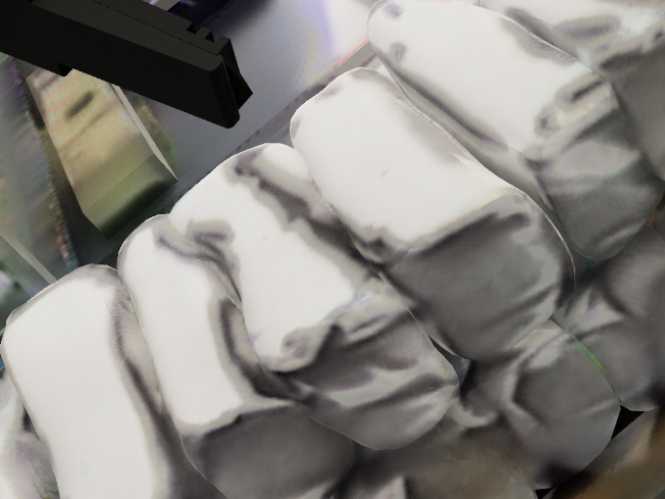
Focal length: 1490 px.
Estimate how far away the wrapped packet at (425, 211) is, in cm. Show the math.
Real size ≈ 6.3 cm
Edge pixels: (365, 261), (482, 165)
Apparent size = √((482 − 365)² + (261 − 165)²) = 151 px
Distance = focal length × real size / apparent size = 1490 × 6.3 / 151 = 62.2 cm
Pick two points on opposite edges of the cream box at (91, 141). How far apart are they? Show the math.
Real size ≈ 7.5 cm
Edge pixels: (61, 161), (136, 114)
Apparent size = √((136 − 61)² + (161 − 114)²) = 89 px
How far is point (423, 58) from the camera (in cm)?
68.8
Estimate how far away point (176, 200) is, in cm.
112.3
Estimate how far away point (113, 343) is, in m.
0.662
